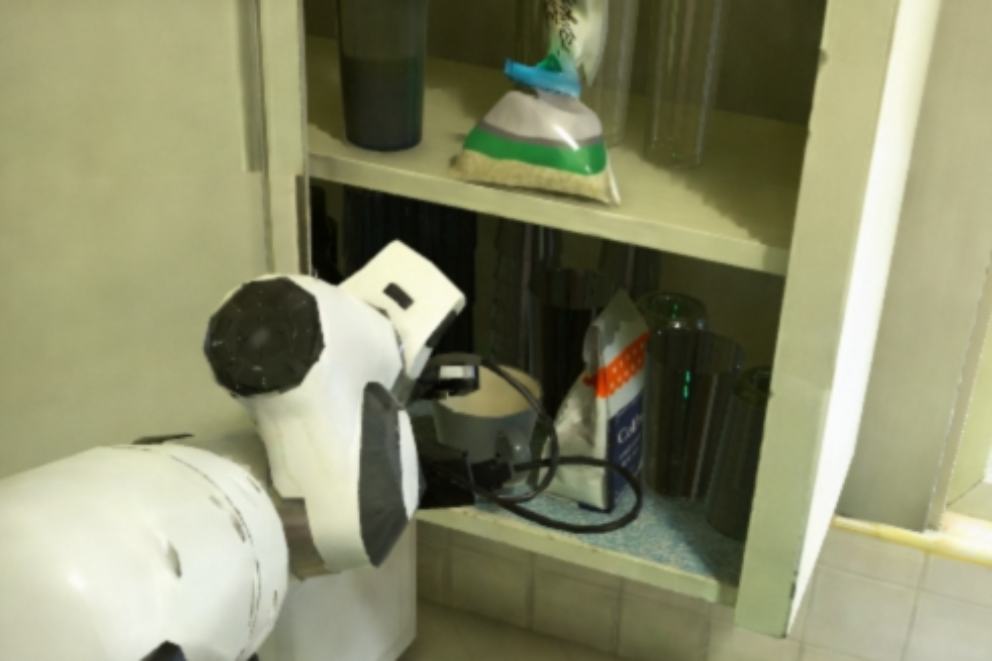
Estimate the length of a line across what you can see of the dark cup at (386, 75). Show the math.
True size ≈ 6.5 cm
Opposite edges: (339, 75), (424, 75)
Size in the image = 424 − 339 = 85 px
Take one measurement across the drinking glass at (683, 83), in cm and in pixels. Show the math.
True size ≈ 5.5 cm
Opposite edges: (648, 81), (716, 85)
Size in the image = √((716 − 648)² + (85 − 81)²) = 68 px
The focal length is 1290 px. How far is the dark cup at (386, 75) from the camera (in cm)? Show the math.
Depth = focal length × true size / size in the image = 1290 × 6.5 / 85 = 98.6 cm
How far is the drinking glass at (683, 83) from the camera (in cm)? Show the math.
Depth = focal length × true size / size in the image = 1290 × 5.5 / 68 = 104.3 cm
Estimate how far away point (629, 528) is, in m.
1.135
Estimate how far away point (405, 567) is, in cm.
142.6
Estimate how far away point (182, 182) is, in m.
0.936
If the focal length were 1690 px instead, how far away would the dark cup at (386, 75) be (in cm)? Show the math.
Depth = focal length × true size / size in the image = 1690 × 6.5 / 85 = 129.2 cm
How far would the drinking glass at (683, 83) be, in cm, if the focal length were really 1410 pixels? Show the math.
Depth = focal length × true size / size in the image = 1410 × 5.5 / 68 = 114.0 cm
